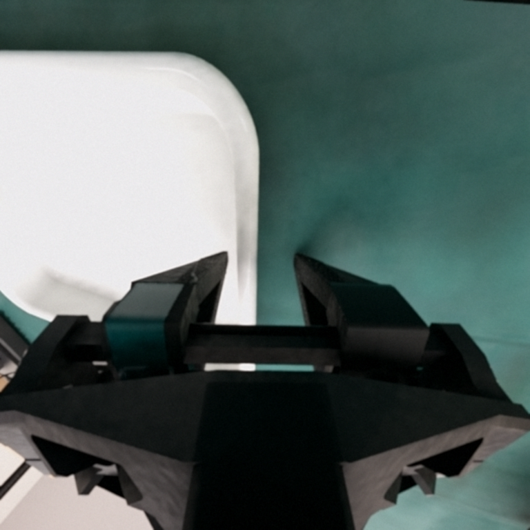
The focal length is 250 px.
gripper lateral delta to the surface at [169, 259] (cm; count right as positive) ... -8
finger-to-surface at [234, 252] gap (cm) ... 3
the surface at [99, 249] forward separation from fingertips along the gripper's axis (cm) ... 7
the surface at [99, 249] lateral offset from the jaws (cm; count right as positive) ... -15
